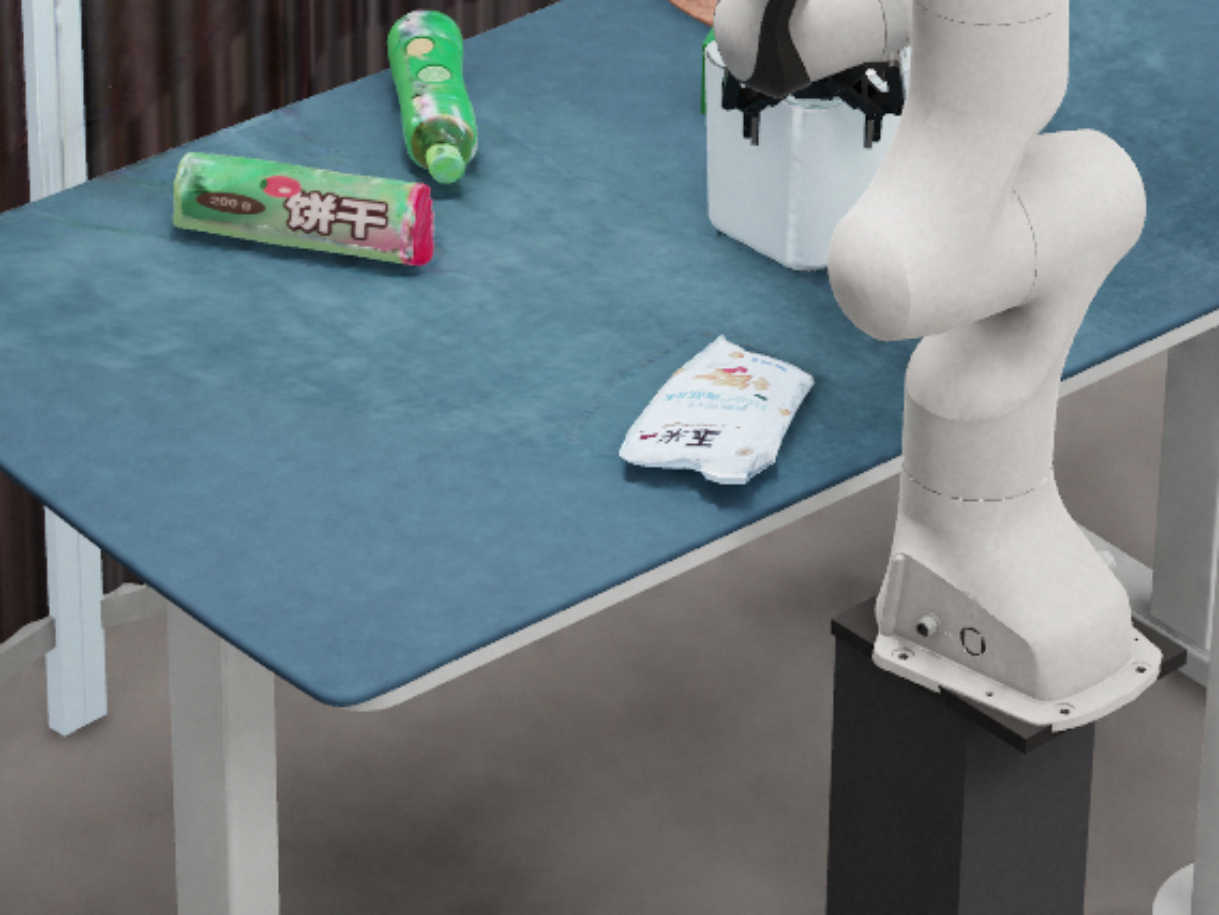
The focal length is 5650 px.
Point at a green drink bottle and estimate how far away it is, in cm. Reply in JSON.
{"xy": [418, 37], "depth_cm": 487.1}
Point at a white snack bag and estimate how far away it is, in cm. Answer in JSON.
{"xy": [748, 412], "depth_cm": 441.2}
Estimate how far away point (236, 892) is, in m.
4.610
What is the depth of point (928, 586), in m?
4.133
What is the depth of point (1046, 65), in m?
3.949
